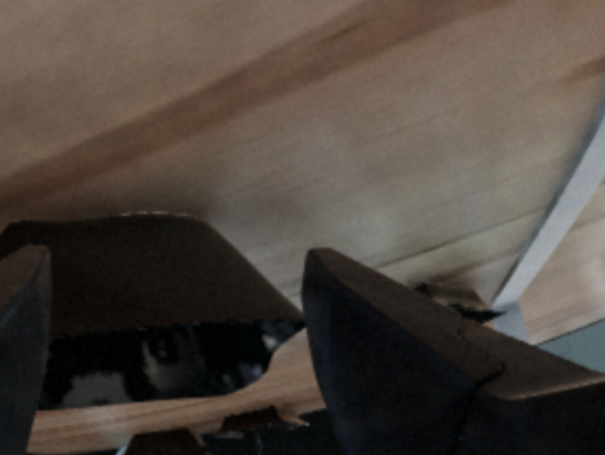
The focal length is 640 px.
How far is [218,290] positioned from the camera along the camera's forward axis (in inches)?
5.26

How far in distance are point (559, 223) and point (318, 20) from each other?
0.517ft

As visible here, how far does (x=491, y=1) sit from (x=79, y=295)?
101mm

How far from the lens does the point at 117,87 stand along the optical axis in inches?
4.22

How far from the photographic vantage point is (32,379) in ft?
0.280

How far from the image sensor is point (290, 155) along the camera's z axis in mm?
143

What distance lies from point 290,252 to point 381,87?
0.268ft

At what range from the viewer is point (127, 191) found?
0.464ft

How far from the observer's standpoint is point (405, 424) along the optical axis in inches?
3.01

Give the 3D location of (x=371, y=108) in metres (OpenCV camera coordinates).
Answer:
(0.015, -0.025, 0.133)

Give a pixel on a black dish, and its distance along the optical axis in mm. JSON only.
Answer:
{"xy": [157, 453], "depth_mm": 516}

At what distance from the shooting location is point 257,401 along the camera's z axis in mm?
461

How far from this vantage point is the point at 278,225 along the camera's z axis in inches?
6.95

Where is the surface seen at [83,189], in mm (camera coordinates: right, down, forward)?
(-49, -8, 136)

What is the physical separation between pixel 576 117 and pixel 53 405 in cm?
17.7
